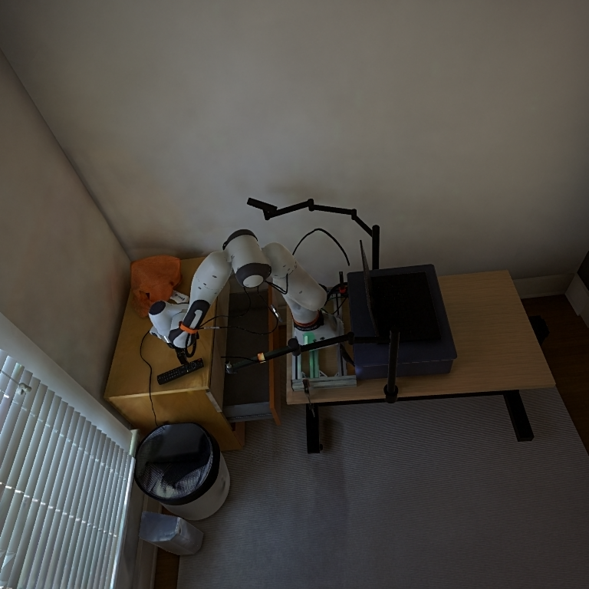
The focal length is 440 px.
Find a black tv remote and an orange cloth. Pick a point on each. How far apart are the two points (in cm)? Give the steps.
Black tv remote: at (180, 370), depth ≈ 196.4 cm
Orange cloth: at (146, 274), depth ≈ 219.6 cm
Gap in the image plane ≈ 49.4 cm
Depth gap = 219.6 − 196.4 = 23.2 cm
Distance = √(gap in the image plane² + depth gap²) = √(49.4² + 23.2²) = 54.6 cm
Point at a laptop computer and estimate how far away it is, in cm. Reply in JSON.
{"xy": [401, 294], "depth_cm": 189.0}
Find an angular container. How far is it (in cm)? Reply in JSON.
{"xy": [187, 541], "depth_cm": 207.8}
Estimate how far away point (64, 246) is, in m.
1.873
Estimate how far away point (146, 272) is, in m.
2.200
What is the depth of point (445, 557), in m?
2.064
